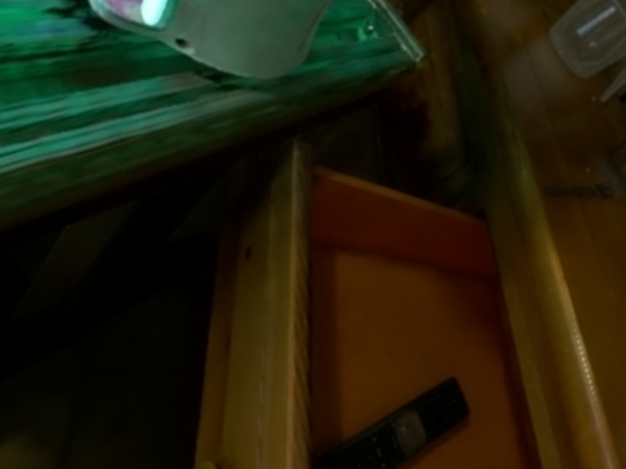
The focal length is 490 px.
Along the viewing direction, how far away is pixel column 231, row 414? Looks like 435 millimeters.
Camera distance of pixel column 171, row 142? It's about 392 millimeters away.
Could you work out the distance between pixel column 171, row 142 and pixel column 95, row 237? ~234 millimeters
Is pixel column 586, row 201 set back farther from the camera than pixel column 69, row 311? No
distance camera pixel column 479, row 361 660 millimeters or so.
